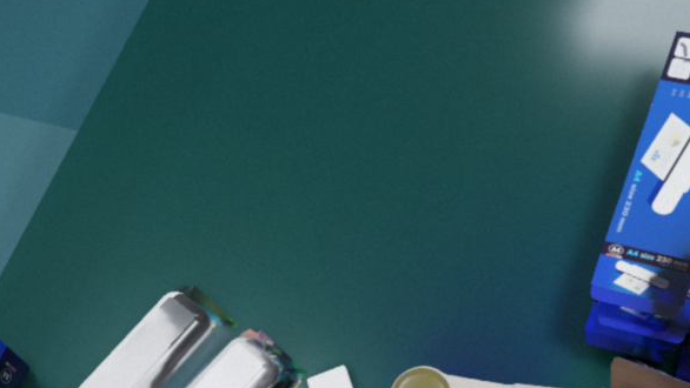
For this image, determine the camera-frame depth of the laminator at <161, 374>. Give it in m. 2.2 m.
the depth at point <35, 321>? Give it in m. 2.4 m.
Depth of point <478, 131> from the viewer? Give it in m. 2.4 m.
